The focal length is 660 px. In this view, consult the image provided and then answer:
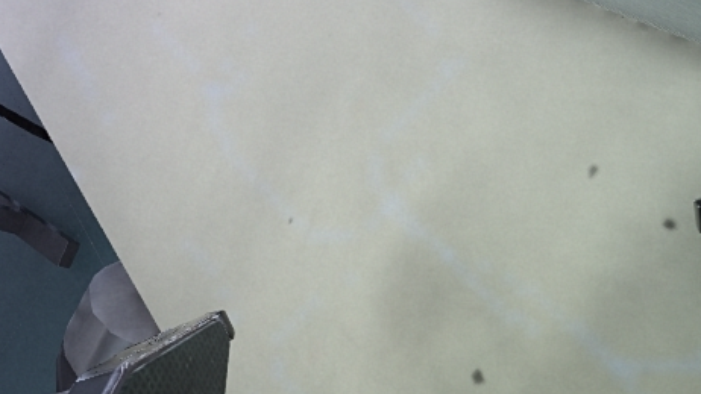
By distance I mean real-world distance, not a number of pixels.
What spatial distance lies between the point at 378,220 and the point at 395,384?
4.4cm

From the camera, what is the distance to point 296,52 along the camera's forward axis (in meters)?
0.23

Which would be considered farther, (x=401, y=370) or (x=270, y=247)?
(x=270, y=247)

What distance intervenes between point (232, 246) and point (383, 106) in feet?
0.22

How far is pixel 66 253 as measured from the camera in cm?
174.8

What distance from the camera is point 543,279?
0.15m

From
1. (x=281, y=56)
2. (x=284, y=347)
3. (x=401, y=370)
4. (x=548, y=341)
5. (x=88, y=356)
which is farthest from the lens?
(x=88, y=356)

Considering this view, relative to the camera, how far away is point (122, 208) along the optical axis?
0.864 feet

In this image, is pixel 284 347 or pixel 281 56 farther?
pixel 281 56

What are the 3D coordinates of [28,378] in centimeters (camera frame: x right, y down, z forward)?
(-81.7, 46.0, 173.5)

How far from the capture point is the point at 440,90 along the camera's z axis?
0.18m

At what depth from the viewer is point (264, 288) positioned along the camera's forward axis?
20.2 cm

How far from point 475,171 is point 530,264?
1.14 inches

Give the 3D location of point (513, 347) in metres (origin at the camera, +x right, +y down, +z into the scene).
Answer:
(0.037, 0.034, 0.149)

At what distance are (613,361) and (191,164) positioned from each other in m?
0.16

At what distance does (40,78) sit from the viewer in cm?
34.6

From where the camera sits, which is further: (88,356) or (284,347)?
(88,356)

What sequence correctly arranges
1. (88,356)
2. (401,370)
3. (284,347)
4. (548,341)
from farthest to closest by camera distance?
(88,356)
(284,347)
(401,370)
(548,341)

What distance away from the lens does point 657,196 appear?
13.8 cm

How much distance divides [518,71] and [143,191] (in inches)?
6.08

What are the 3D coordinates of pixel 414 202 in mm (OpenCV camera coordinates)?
(17, 1, 177)

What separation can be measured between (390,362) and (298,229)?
2.09 inches

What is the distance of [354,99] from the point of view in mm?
202
